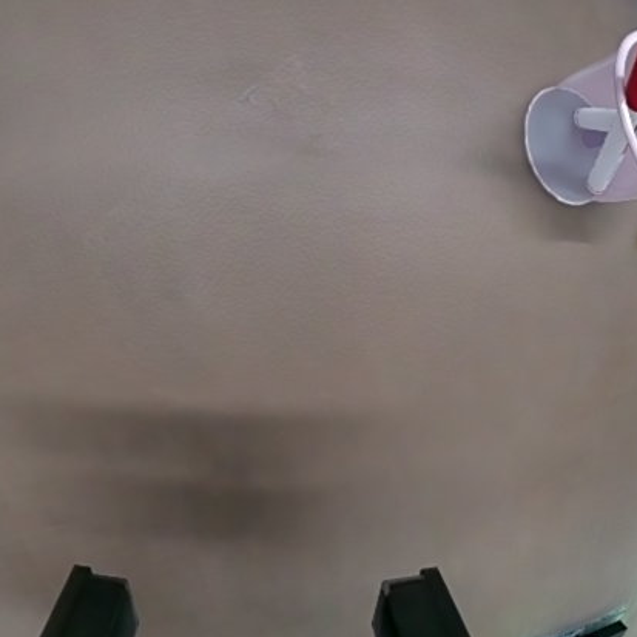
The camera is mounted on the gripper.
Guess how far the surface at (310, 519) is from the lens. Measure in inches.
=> 10.6 inches.
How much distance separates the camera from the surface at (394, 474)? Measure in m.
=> 0.271 metres from the camera.
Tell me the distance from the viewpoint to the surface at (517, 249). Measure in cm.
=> 25.7 centimetres.
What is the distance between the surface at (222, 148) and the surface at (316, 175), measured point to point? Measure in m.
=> It comes to 0.054 metres.
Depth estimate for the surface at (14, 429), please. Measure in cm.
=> I'd say 23.3 centimetres.
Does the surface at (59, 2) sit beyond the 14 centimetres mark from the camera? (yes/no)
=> Yes.
